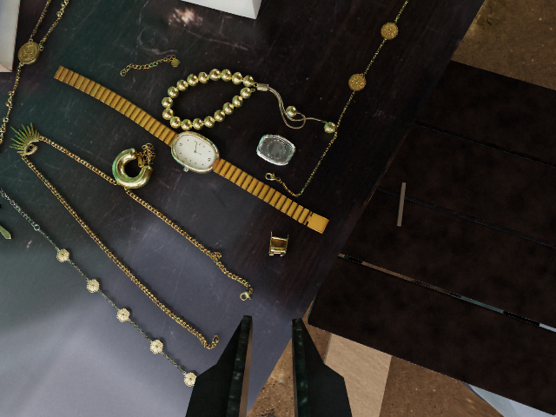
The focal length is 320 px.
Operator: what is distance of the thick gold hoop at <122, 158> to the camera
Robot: It's about 199mm away.
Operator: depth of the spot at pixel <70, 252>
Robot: The spot at pixel <70, 252> sits about 202mm away.
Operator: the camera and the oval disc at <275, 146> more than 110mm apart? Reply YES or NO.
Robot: YES
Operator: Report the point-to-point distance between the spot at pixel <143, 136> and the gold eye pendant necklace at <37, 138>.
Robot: Estimated: 70mm.
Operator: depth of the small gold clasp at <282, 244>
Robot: Approximately 194mm.
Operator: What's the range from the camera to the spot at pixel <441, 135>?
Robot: Approximately 444mm.
